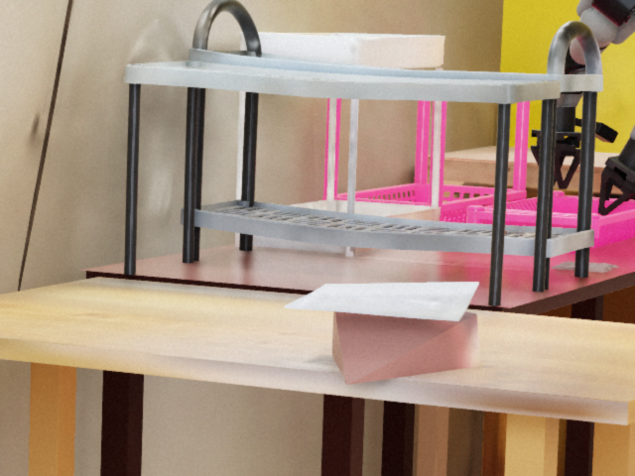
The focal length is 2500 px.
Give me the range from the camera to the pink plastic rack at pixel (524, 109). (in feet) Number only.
15.1
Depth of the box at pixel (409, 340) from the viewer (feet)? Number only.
9.1
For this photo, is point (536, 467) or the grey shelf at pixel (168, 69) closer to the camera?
point (536, 467)
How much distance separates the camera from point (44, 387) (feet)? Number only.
10.9
